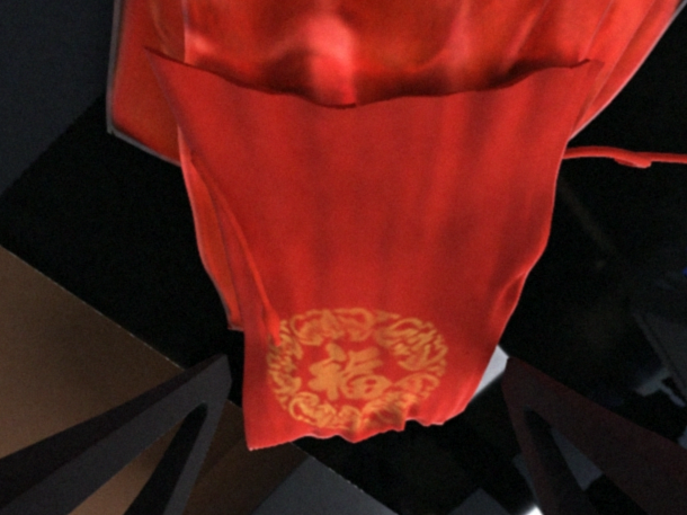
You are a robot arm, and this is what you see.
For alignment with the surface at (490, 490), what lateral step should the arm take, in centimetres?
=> 5.9 centimetres right
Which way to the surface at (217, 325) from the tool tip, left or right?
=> Left
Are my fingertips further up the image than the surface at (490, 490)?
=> Yes
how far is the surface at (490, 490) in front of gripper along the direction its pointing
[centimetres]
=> 0.8 centimetres
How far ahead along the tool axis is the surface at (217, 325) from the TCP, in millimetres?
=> 12 millimetres
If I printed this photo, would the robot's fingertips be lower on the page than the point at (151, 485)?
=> No
